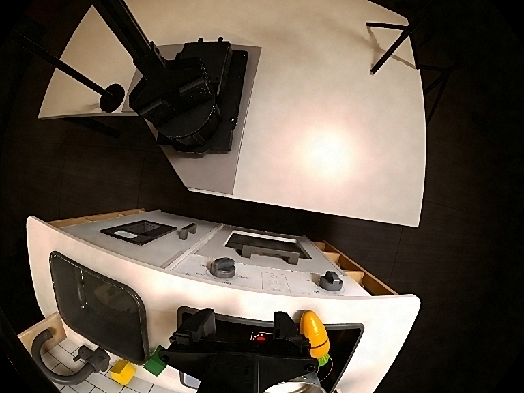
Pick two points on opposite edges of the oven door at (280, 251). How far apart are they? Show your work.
True size ≈ 29.8 cm
Opposite edges: (209, 240), (327, 259)
Size in pixels = √((327 - 209)² + (259 - 240)²) = 120 px
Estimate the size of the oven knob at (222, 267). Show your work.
True size ≈ 3.2 cm
Opposite edges: (222, 257), (222, 278)
Size in pixels = 278 - 257 = 21 px
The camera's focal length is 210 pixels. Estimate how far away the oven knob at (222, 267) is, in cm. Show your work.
Distance from the camera = focal length × true size / size in pixels = 210 × 3.2 / 21 = 32.0 cm
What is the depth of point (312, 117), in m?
0.363
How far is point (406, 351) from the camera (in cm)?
82.8
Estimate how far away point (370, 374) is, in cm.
25.1
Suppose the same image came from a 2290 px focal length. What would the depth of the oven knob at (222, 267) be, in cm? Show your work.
Distance from the camera = focal length × true size / size in pixels = 2290 × 3.2 / 21 = 349.0 cm
